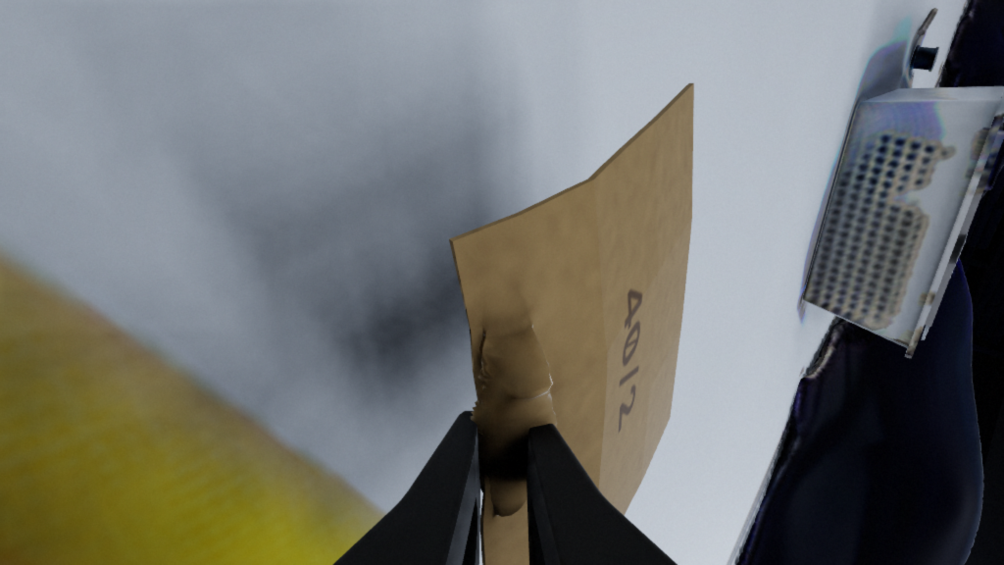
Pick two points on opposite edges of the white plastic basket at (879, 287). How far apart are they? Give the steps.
Real span: about 27.1 cm
Edges: (850, 322), (940, 87)
Span in the image = sqrt((940 - 850)^2 + (322 - 87)^2) = 252 px
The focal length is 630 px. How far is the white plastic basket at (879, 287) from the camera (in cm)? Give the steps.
Depth = focal length * real span / span in the image = 630 * 27.1 / 252 = 67.8 cm
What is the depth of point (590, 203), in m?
0.11
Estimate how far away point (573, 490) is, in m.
0.08
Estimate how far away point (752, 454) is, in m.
0.76
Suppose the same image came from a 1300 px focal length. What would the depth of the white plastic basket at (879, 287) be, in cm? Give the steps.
Depth = focal length * real span / span in the image = 1300 * 27.1 / 252 = 139.8 cm
